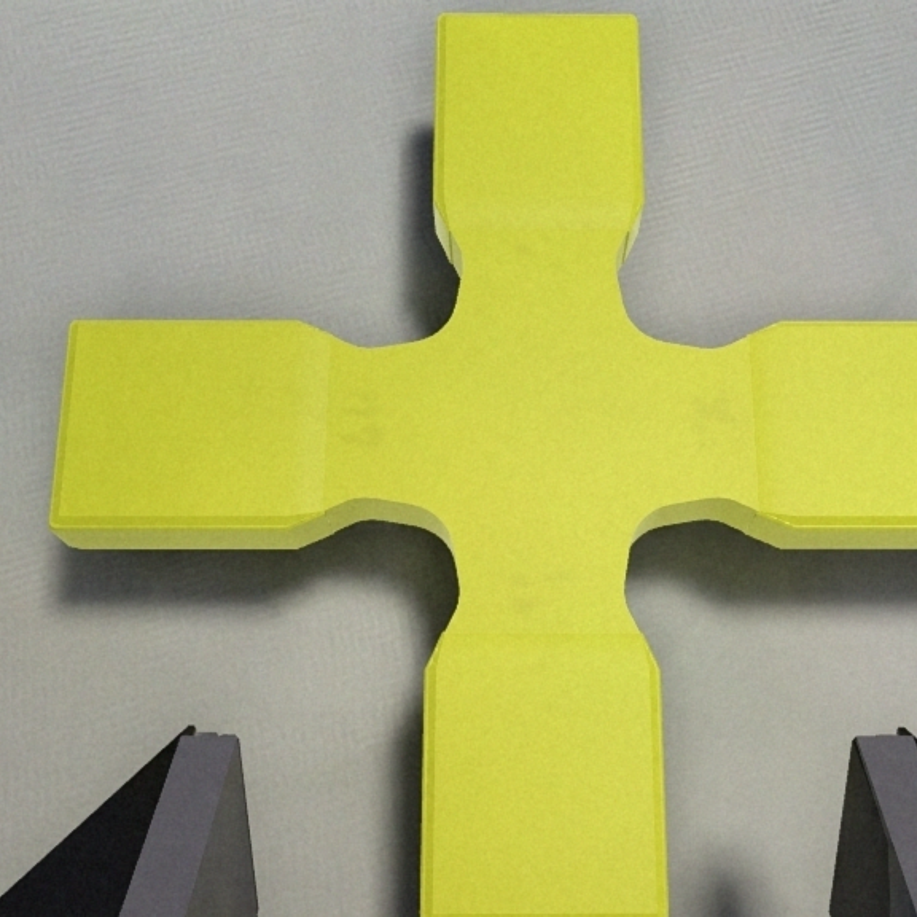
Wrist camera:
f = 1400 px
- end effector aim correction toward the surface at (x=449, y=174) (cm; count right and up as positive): [-1.3, 5.4]
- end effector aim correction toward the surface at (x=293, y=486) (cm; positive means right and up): [-3.3, 2.1]
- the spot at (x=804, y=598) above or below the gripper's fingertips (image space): above
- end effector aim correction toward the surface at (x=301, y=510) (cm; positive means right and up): [-3.1, 1.9]
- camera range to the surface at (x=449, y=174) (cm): 19.8
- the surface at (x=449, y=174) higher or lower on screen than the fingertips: higher
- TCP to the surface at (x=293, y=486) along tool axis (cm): 3.5
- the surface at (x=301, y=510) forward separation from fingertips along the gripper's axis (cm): 3.3
